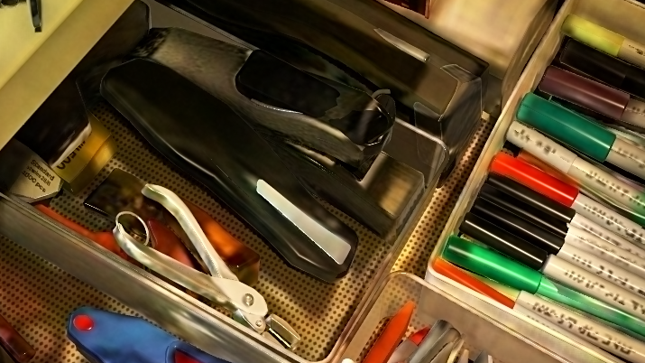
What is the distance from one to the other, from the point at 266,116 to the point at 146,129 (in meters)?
0.066

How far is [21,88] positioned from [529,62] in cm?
30.5

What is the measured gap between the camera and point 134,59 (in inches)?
23.44

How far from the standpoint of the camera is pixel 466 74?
613 mm

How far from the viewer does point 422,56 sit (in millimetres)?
602

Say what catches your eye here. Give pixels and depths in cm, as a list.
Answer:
- blue scissors (137, 349): 54.1 cm
- dark stapler (319, 241): 57.5 cm

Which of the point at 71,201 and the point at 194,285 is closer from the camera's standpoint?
the point at 194,285

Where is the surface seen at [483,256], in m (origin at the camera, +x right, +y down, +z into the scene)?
(0.085, 0.040, 0.567)

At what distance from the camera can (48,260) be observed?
1.940 ft

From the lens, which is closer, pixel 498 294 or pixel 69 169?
pixel 498 294

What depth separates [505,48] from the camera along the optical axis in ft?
2.106

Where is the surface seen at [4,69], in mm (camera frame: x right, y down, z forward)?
(-122, -43, 415)

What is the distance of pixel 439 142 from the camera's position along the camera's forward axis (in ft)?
1.944

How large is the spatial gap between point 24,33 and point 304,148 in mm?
212

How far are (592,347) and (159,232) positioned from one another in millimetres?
232

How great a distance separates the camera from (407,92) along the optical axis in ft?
1.957

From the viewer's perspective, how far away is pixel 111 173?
609 mm

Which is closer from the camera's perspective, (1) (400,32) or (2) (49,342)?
(2) (49,342)
